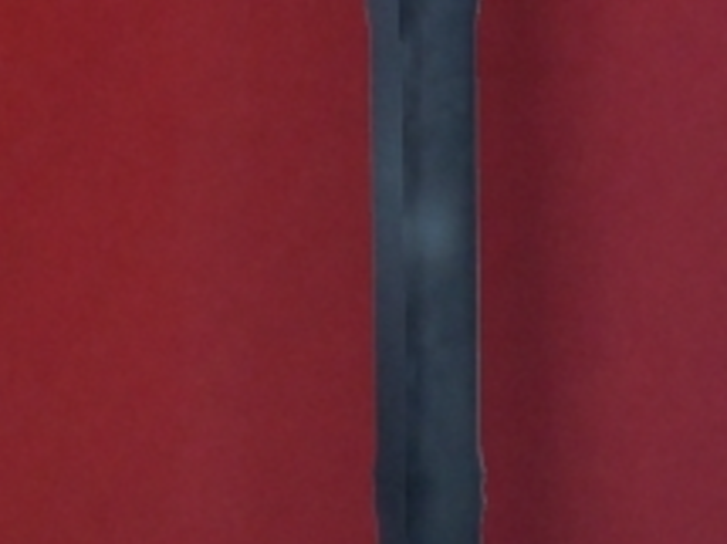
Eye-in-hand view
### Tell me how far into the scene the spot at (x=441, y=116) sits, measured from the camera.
17.0 cm

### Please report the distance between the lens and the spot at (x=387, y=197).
17.1 cm

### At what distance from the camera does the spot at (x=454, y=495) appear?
17.2 cm

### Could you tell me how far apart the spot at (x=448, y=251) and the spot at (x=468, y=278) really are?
0.4 cm

